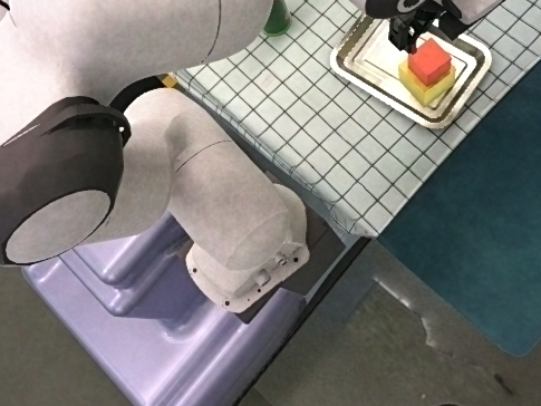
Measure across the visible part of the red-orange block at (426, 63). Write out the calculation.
True size ≈ 6.5 cm
Edge pixels: (415, 75), (442, 48)
Size in the image = √((442 - 415)² + (75 - 48)²) = 38 px
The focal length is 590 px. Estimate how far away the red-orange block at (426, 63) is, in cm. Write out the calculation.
Depth = focal length · true size / size in the image = 590 · 6.5 / 38 = 100.9 cm
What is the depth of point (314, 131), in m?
1.067
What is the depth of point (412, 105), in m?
1.048
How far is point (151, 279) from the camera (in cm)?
109.4
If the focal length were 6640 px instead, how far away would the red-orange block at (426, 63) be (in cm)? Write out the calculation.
Depth = focal length · true size / size in the image = 6640 · 6.5 / 38 = 1135.8 cm
